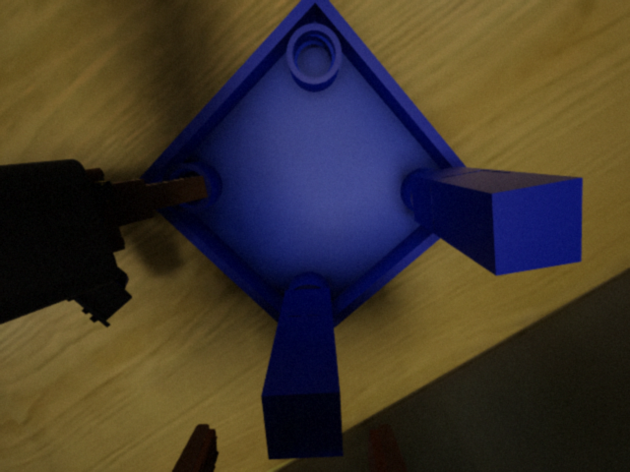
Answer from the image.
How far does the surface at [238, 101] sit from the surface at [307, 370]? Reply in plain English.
Measured point to point, the surface at [307, 370] and the surface at [238, 101] are 17.1 centimetres apart.
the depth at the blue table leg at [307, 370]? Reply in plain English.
Measured from the camera, the blue table leg at [307, 370] is 13.5 centimetres away.
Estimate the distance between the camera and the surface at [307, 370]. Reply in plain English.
Along the camera's viewing axis, the surface at [307, 370] is 13.5 centimetres out.
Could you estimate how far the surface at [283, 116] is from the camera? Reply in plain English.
The distance between the lens and the surface at [283, 116] is 22.0 centimetres.
